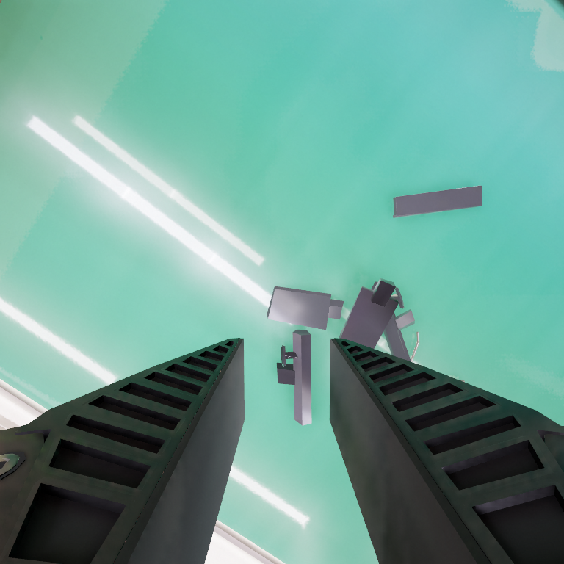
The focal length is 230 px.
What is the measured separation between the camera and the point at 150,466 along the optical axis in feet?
0.091

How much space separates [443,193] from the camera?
0.105 metres

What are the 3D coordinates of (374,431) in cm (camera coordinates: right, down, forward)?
(1.6, 2.6, 4.0)

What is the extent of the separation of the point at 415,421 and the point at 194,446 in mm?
34

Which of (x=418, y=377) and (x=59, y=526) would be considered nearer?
(x=59, y=526)

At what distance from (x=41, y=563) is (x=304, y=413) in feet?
0.347

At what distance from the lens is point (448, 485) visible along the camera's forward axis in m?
0.025

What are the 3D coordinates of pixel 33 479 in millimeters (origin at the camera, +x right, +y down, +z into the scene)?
(-28, 22, 26)

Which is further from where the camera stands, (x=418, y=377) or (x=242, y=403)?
(x=242, y=403)

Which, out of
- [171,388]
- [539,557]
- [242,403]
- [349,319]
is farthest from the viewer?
[349,319]

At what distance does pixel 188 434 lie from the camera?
1.30 inches

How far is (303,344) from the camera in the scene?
0.108 m

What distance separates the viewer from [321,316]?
110 mm

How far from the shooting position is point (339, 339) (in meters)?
0.072

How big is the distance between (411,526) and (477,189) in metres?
0.126

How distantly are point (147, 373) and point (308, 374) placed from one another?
0.077 meters

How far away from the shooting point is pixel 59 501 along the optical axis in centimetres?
2.5
